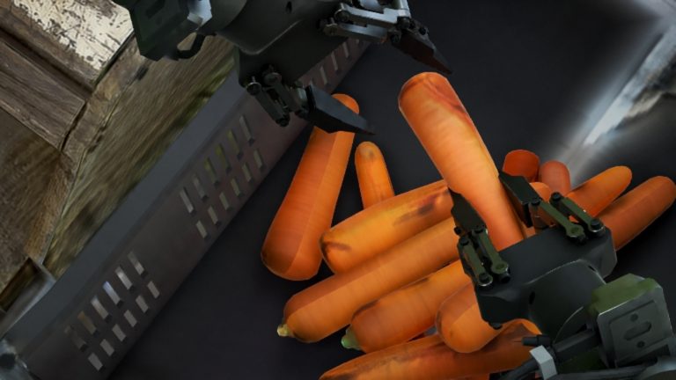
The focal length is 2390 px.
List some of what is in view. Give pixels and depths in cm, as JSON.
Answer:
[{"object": "orange carrot", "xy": [457, 129], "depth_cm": 153.5}]

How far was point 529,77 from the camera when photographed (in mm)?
1831

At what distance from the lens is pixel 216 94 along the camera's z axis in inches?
63.98

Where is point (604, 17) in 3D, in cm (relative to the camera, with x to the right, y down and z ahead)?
(20.5, -13.3, 184.0)

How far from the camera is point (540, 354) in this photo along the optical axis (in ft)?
4.344

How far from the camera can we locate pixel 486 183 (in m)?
1.523

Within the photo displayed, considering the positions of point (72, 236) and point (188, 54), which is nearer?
point (188, 54)

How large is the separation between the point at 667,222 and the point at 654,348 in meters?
0.468

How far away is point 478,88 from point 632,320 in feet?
1.742

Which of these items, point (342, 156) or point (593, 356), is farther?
point (342, 156)

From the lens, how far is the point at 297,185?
1.781 meters

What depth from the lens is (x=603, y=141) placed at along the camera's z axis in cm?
181.4

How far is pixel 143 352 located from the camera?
1.787 m

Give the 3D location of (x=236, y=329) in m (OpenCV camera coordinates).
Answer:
(-0.076, 0.104, 1.789)

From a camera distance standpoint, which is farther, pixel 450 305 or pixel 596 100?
pixel 596 100

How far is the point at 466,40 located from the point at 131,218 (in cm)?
37.0

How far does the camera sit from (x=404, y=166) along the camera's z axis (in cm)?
181.7

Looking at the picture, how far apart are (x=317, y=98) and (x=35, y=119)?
257 millimetres
